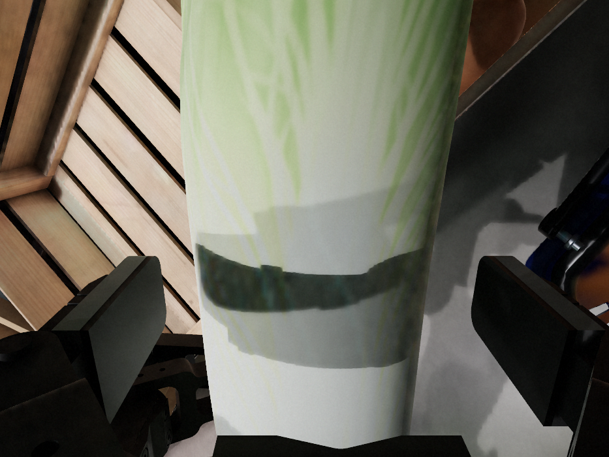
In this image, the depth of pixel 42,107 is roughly 20.2 in.
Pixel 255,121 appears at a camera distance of 3.3 in.
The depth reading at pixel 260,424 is 4.8 in.
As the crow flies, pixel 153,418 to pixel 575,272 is 11.8 in.
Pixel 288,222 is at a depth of 3.8 in.
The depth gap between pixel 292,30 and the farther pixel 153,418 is 3.2 in.
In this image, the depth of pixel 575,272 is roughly 11.8 in.
